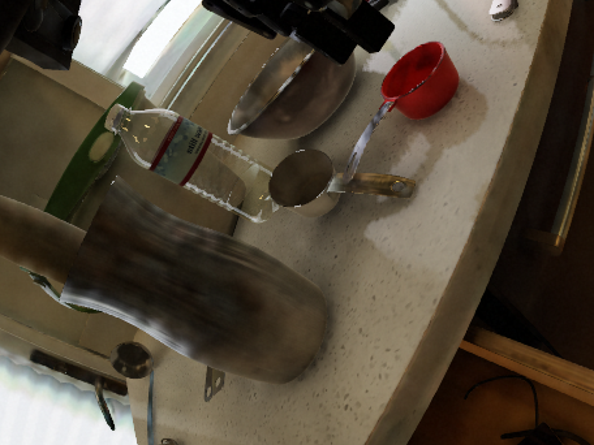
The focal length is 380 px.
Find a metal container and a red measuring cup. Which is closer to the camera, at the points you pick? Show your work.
Metal container: at (141, 243), depth ≈ 18.4 cm
Red measuring cup: at (410, 76), depth ≈ 28.0 cm
Comparison: 18.4 < 28.0
Closer to the camera: metal container
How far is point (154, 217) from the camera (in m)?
0.196
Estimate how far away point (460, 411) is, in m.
0.308
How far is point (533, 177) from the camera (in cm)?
24.3
